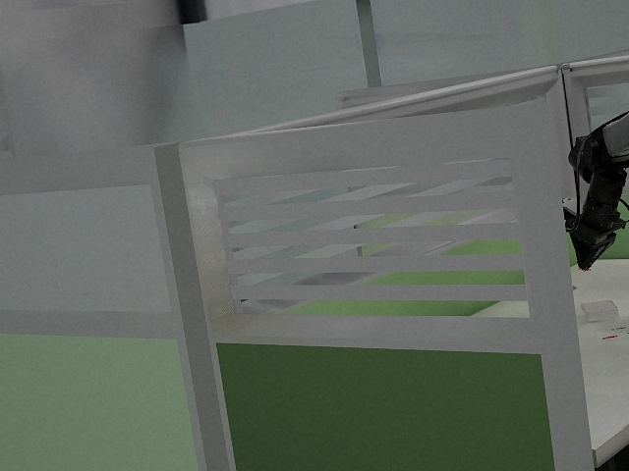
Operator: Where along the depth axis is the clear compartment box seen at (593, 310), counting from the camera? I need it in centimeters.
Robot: About 234 cm.
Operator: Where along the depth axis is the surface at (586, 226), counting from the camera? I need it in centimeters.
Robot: About 224 cm.
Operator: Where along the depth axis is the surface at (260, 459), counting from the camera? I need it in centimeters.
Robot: About 192 cm.
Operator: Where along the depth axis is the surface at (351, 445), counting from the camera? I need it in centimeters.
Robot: About 181 cm.
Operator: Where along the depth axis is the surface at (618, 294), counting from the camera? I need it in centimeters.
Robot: About 251 cm.
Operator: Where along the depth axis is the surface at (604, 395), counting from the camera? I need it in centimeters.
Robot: About 186 cm.
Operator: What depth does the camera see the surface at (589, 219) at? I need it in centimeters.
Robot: About 223 cm.
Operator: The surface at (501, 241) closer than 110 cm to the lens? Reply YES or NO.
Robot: NO.
